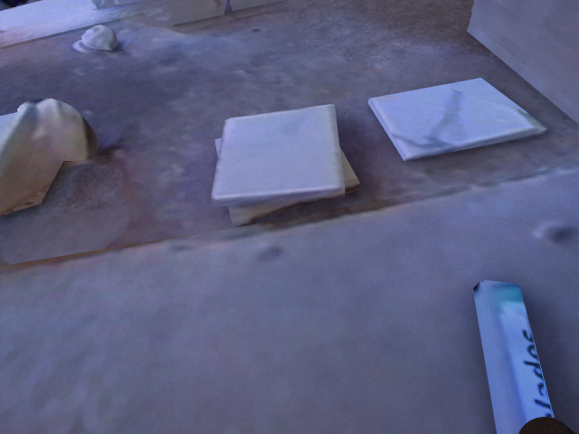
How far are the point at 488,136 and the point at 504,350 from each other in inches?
6.48

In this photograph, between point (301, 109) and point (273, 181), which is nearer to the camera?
point (273, 181)

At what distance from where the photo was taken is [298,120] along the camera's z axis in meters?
0.245

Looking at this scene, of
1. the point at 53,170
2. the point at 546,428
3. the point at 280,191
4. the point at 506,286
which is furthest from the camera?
the point at 53,170

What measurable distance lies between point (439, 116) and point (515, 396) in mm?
206

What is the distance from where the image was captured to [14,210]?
264mm

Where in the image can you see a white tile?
(307, 155)

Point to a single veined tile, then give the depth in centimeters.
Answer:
[492, 115], 22.7 centimeters

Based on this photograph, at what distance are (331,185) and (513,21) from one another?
0.792ft

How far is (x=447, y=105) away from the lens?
243 millimetres

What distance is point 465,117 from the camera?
23.0 cm

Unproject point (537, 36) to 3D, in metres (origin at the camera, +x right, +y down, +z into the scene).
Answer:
(0.210, -0.152, 0.231)

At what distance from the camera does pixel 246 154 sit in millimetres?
231

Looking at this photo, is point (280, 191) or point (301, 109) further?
point (301, 109)

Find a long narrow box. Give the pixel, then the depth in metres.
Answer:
[503,326], 0.130 metres

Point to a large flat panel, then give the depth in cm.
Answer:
(508,35), 26.0 cm

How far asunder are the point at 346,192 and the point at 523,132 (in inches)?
5.71

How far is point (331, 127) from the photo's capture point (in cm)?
23.3

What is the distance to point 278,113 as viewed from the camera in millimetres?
257

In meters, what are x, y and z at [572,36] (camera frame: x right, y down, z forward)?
(0.211, -0.135, 0.204)

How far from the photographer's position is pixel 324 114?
24.5 centimetres
